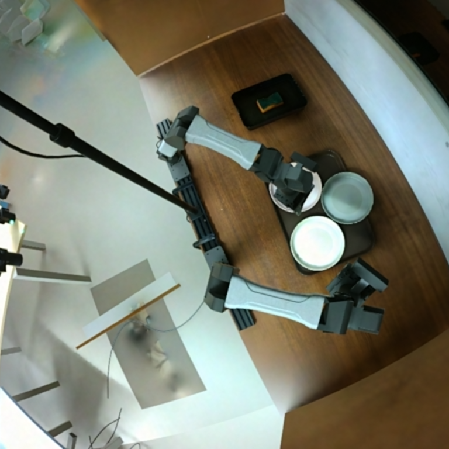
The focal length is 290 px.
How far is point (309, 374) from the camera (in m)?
0.918
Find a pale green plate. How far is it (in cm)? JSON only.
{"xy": [340, 203], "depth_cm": 99.9}
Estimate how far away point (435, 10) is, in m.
0.471
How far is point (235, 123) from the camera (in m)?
1.115
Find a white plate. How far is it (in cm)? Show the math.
Location: (319, 252)
Opposite edges: (290, 243), (344, 243)
Apparent size = 344 - 290 = 54 px
Physical size ≈ 18.6 cm
Depth = focal length · physical size / apparent size = 290 · 18.6 / 54 = 99.9 cm
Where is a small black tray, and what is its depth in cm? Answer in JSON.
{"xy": [272, 85], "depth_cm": 111.6}
